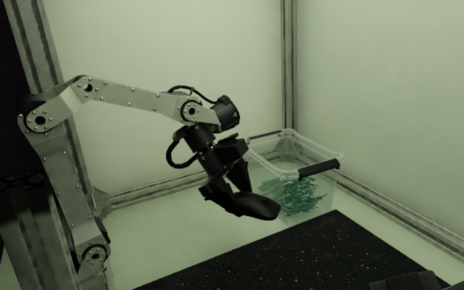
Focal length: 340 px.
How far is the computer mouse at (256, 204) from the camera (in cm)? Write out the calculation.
True size ≈ 5.1 cm
Opposite edges: (253, 217), (259, 194)
Size in the image = sqrt((259 - 253)^2 + (217 - 194)^2) = 24 px
Depth = focal length * true size / size in the image = 340 * 5.1 / 24 = 72.2 cm
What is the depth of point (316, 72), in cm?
109.9
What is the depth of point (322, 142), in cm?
115.6
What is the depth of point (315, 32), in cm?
106.3
